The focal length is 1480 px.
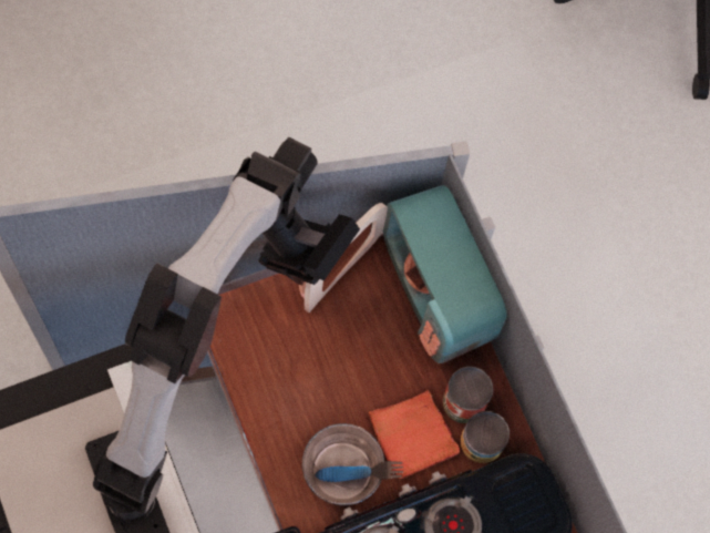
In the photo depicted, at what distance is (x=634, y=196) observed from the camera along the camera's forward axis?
3.125 metres

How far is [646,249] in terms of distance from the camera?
10.123 feet

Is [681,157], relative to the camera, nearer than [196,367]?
No

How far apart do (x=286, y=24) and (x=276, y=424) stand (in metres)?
1.280

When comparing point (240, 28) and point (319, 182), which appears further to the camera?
point (240, 28)

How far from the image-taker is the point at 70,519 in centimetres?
212.6

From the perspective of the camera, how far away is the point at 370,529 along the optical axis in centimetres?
209.5

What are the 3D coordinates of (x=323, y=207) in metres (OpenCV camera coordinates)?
(-0.047, -0.088, 2.243)

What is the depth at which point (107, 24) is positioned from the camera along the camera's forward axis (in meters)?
3.202

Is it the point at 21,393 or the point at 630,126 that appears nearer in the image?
the point at 21,393

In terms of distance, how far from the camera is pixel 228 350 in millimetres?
2225

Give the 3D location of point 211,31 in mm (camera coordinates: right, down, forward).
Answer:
(-308, -504, 3208)

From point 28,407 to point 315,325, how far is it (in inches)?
17.16

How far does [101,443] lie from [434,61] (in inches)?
54.47

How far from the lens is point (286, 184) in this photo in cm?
192.8

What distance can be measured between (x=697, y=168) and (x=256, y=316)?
1.298 m

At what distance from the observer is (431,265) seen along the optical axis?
212.3 cm
